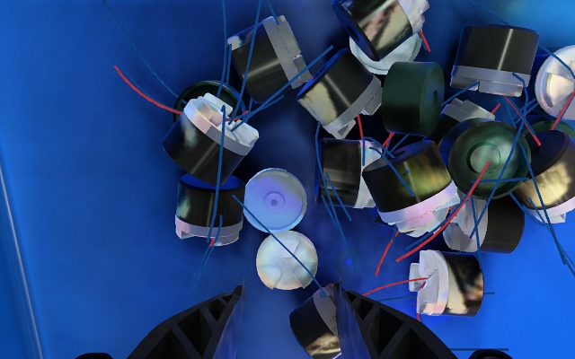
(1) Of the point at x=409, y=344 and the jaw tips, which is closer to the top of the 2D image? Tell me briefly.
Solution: The jaw tips are closer to the top edge than the point at x=409, y=344.
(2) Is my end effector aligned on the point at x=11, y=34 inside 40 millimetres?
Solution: No.
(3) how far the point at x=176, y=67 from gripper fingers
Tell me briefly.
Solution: The gap is 70 millimetres.
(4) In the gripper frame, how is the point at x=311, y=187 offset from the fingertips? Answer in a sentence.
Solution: It's 7 millimetres right, 24 millimetres up and 8 millimetres forward in the gripper's frame.
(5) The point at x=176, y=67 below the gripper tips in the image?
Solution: No.
